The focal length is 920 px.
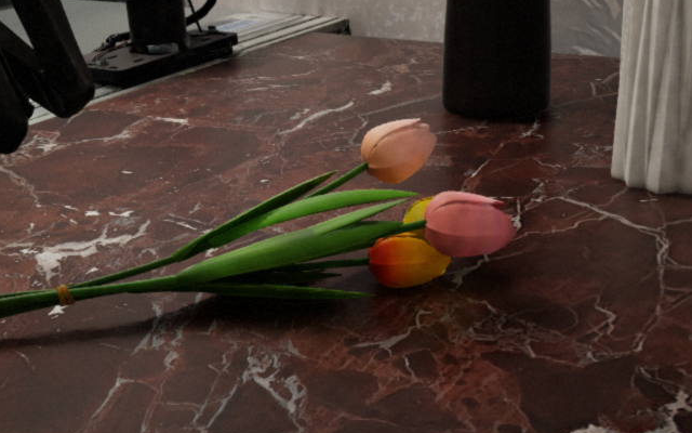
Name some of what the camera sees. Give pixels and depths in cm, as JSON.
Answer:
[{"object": "flowers", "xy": [475, 234], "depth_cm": 46.7}]

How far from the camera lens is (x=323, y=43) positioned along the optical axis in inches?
44.42

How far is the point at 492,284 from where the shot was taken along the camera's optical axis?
1.686ft

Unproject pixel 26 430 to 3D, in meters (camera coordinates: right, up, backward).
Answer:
(-0.141, -0.094, -0.401)

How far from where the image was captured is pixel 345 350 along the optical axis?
0.454 m

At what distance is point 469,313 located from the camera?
484mm

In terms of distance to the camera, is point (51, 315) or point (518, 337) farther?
point (51, 315)

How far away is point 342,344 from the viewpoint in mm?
459

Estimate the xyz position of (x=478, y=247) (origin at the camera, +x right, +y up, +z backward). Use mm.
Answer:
(68, -16, -474)

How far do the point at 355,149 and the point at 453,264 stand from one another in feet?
0.738

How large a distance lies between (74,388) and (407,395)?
0.515 ft

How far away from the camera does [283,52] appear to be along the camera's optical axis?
1.092 metres

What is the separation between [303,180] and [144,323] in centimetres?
22.4

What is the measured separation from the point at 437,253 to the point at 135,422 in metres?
0.190

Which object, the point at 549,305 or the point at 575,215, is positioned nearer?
the point at 549,305

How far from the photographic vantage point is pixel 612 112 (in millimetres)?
811

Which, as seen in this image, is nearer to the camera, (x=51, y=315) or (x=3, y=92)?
(x=3, y=92)

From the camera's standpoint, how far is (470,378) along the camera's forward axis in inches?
16.79
